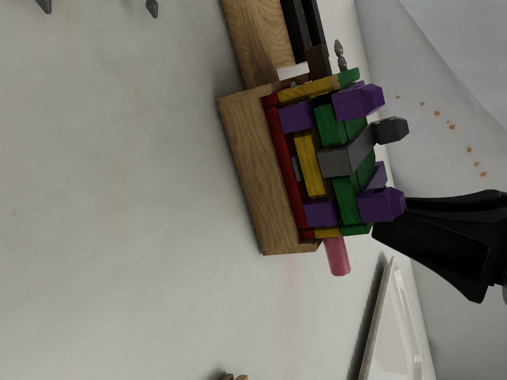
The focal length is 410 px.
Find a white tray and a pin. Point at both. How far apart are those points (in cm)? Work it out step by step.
White tray: at (398, 347), depth: about 50.7 cm
Pin: at (331, 247), depth: about 23.3 cm
Difference across the image: about 21.0 cm
Depth difference = 50.7 - 23.3 = 27.4 cm
Straight-line distance = sqrt(difference across the image^2 + depth difference^2) = sqrt(21.0^2 + 27.4^2) = 34.5 cm
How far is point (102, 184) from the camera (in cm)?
15.3
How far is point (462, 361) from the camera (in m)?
0.718
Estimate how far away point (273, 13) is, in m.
0.296
